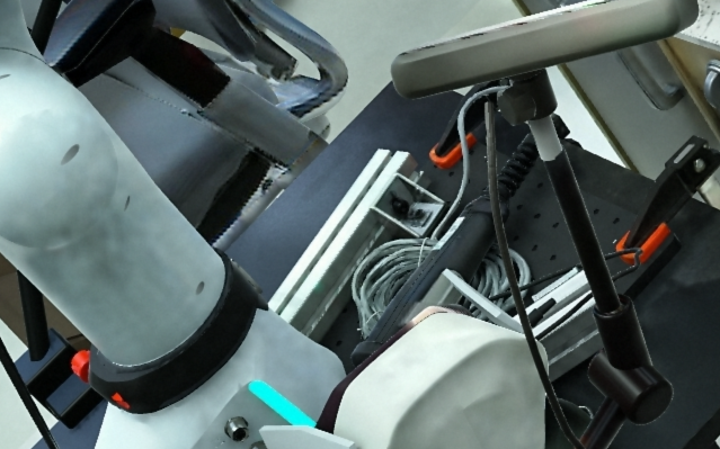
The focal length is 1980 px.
Q1. Estimate the camera's range to the grey cable located at column 400, row 250. (Unit: m)
A1. 1.60 metres.

Q2. How far does the spot at column 238, row 432 lie from the point of view of this shot, in m?
A2. 1.42 metres.

Q3. Is the spot at column 668, row 143 further away from the camera than the spot at column 508, row 170? (yes/no)
A3. Yes.

Q4. How far off is the spot at column 633, row 361 from the grey cable located at column 400, row 250, in m?
A4. 0.43 metres.

Q5. Is the spot at column 270, row 120 at a shallower depth than the spot at column 633, row 361? (yes/no)
A5. No.

Q6. What is the depth value of the spot at column 685, row 170, in m?
A6. 1.47 metres.

Q7. How far off is the spot at column 179, row 332 from whoever took this picture, in m?
A7. 1.39 metres.

